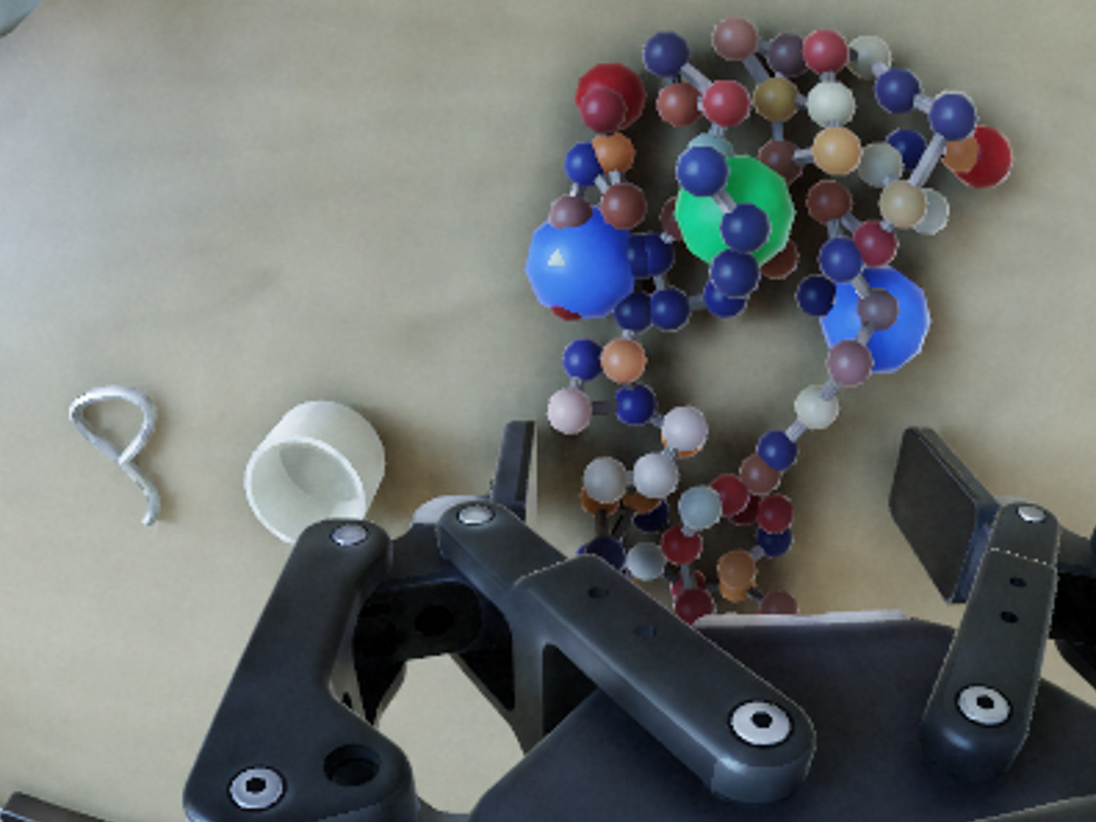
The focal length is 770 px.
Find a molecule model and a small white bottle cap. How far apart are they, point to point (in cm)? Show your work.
Molecule model: pixel (751, 211), depth ≈ 12.0 cm
Small white bottle cap: pixel (300, 471), depth ≈ 16.3 cm
Offset in the image plane ≈ 10.3 cm
Depth offset = 16.3 − 12.0 = 4.3 cm
Straight-line distance = √(offset in the image plane² + depth offset²) = √(10.3² + 4.3²) = 11.2 cm
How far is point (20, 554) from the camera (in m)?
0.174
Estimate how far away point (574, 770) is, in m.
0.073
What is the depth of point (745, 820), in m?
0.067
